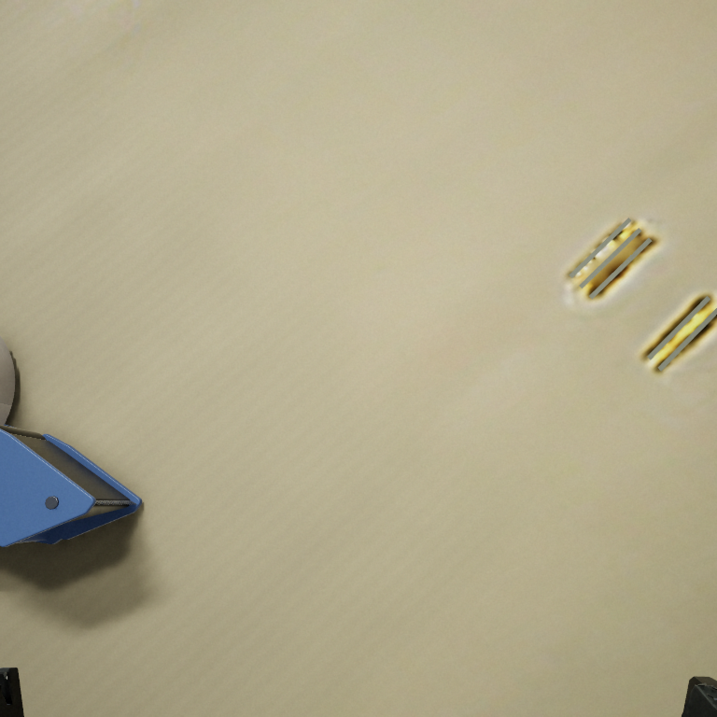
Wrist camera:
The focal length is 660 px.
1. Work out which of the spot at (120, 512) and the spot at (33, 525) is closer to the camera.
The spot at (33, 525)
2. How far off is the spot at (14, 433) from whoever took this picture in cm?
About 26.9 centimetres
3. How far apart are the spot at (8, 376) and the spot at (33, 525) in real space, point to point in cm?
About 8.7 centimetres
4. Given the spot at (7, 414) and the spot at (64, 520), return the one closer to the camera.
The spot at (64, 520)
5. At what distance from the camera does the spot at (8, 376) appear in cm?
About 29.8 centimetres
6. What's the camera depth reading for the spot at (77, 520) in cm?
About 28.8 centimetres
